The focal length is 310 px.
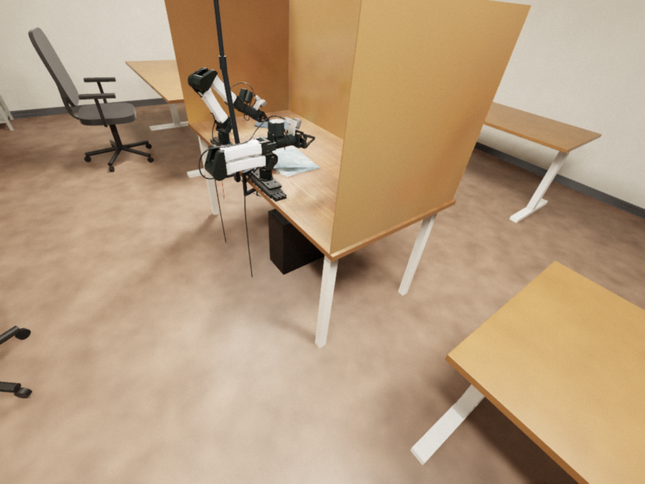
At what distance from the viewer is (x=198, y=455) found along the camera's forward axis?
4.162 feet

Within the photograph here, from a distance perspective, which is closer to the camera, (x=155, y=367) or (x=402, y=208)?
(x=402, y=208)

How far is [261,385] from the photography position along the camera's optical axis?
1.511m

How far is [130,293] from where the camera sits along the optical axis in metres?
1.877

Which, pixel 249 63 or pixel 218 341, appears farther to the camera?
pixel 249 63

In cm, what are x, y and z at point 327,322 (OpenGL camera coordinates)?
(2.8, -41.3, -157.3)

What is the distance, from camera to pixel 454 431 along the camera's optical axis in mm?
1417

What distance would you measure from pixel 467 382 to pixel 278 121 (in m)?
1.614

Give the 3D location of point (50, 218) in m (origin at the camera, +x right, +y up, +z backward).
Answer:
(-2.111, 0.183, -2.372)

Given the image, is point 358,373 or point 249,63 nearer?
point 358,373

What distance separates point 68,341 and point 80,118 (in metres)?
2.137

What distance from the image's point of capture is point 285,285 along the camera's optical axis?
203.0cm

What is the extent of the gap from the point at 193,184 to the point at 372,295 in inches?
79.03

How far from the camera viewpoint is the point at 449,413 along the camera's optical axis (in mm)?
1443

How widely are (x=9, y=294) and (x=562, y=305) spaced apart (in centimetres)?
278.7

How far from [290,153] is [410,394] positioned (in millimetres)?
1465

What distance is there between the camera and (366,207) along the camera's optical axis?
1.154m

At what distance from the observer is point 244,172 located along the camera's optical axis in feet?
5.132

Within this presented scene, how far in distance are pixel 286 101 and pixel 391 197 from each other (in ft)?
5.498

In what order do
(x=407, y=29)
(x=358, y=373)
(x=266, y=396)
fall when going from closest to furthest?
(x=407, y=29) < (x=266, y=396) < (x=358, y=373)

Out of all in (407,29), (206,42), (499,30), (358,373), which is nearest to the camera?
(407,29)

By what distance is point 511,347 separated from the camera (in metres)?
0.923

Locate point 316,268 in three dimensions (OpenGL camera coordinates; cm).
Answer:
(-4.2, -19.0, -217.1)
